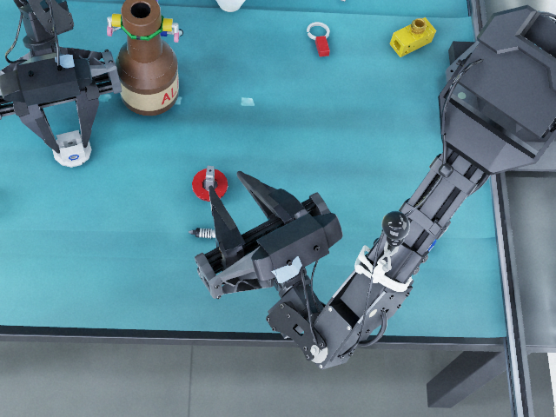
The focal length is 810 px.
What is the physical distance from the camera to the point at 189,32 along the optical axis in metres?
1.105

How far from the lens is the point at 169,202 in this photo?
3.273 feet

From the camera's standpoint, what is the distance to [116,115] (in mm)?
1042

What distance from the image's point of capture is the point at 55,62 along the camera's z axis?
833mm

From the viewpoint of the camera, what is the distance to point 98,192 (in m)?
0.995

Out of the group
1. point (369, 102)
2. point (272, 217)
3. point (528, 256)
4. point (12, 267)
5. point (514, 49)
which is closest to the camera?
point (514, 49)

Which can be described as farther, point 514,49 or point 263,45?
point 263,45

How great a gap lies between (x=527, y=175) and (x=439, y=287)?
0.686 feet

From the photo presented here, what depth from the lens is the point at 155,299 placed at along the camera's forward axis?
94.5 centimetres

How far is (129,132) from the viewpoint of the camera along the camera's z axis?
103.3cm

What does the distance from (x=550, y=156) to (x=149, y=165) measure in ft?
1.665

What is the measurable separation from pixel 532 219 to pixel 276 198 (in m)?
0.374

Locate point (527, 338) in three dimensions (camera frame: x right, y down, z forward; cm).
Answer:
(29.9, 15.5, 97.0)

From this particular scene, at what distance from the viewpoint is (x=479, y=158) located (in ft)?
2.307

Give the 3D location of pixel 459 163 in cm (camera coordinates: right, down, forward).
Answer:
(16.0, -4.0, 71.7)

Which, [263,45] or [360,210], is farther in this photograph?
[263,45]

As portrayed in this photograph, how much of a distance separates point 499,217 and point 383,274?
322 mm
